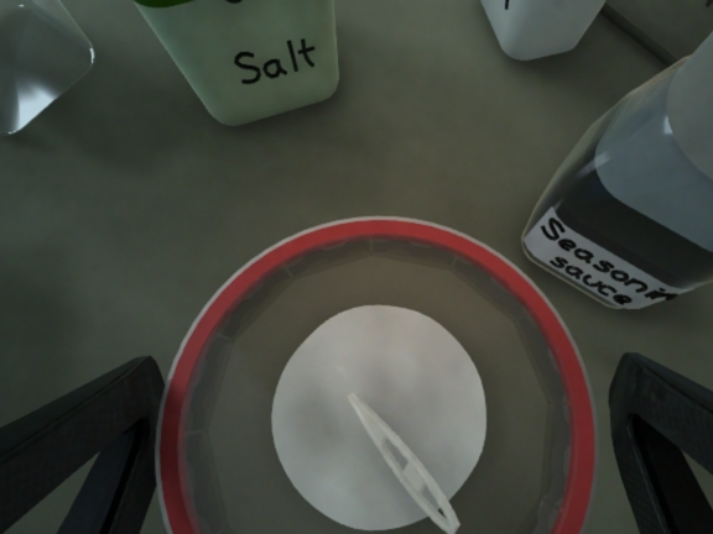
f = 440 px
(1) Check which of the white salt container at pixel 240,45 and the sauce bottle at pixel 626,254 is farther from the camera.
Solution: white salt container
(2) How much depth separates pixel 142,373 from pixel 194,6? I need it in millimeters.
Solution: 56
(3) What distance separates pixel 232,30 from the camera? I need it in millimeters.
Solution: 158
